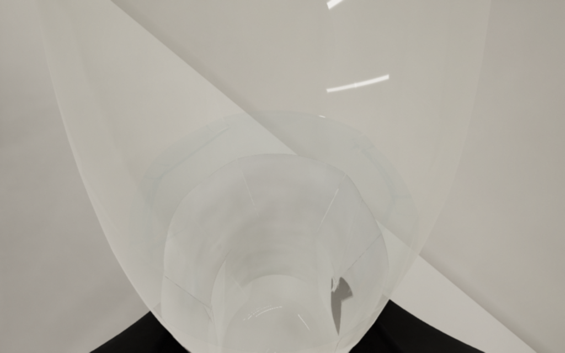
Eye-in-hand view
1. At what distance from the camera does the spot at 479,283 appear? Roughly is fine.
approximately 32 cm
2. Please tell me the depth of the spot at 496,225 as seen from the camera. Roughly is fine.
approximately 28 cm
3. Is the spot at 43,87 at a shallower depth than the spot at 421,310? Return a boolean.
true
